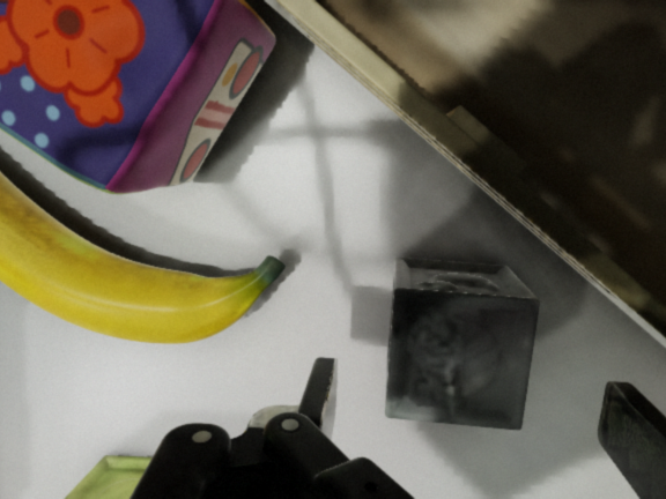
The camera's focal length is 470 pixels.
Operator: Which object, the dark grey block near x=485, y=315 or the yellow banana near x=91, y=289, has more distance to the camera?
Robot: The yellow banana.
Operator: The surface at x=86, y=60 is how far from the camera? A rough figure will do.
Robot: 15 centimetres.
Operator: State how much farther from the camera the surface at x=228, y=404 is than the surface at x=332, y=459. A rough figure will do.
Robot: 16 centimetres.
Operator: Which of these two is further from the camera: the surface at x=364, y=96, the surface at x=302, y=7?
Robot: The surface at x=364, y=96.
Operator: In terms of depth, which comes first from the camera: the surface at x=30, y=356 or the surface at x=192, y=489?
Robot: The surface at x=192, y=489.
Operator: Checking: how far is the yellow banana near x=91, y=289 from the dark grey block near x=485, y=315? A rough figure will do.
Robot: 16 centimetres.
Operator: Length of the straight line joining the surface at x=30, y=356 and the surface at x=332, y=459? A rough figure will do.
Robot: 23 centimetres.
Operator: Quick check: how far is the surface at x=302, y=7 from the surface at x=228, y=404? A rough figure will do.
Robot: 20 centimetres.
